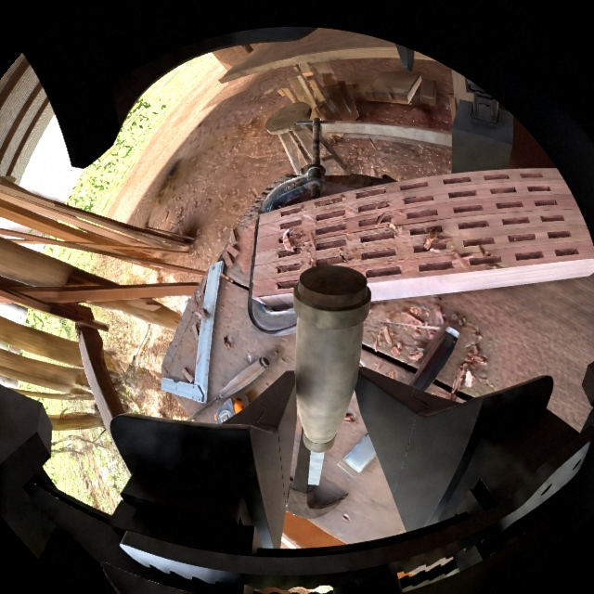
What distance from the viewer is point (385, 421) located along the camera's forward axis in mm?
73

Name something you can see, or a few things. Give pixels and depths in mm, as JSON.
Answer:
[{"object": "wooden stool", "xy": [286, 123], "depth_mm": 937}, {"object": "brown handled file", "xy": [243, 375], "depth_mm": 414}, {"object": "silver steel try square", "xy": [202, 373], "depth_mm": 475}, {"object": "black handled wide chisel", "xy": [437, 357], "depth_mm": 289}, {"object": "wood handled chisel", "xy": [329, 351], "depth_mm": 81}]

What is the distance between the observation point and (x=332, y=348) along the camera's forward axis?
0.262ft

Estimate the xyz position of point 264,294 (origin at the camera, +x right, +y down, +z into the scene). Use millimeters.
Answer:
(-47, -3, 374)

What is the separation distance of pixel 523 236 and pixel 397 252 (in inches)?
7.19

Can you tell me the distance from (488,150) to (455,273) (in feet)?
1.27

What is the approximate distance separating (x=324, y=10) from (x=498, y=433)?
66 millimetres

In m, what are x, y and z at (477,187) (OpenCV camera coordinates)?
(0.252, -0.154, 0.268)

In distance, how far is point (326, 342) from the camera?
79 millimetres

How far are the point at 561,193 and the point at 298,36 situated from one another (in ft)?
1.46

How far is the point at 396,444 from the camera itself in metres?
0.07

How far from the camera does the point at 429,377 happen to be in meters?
0.29

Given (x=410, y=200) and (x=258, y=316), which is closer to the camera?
(x=410, y=200)

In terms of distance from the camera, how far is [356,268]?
0.32m

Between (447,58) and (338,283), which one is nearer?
(447,58)

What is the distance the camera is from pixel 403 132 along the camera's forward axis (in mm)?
1066

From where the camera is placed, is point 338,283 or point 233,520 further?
point 338,283

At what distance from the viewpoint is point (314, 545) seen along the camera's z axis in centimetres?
58.1
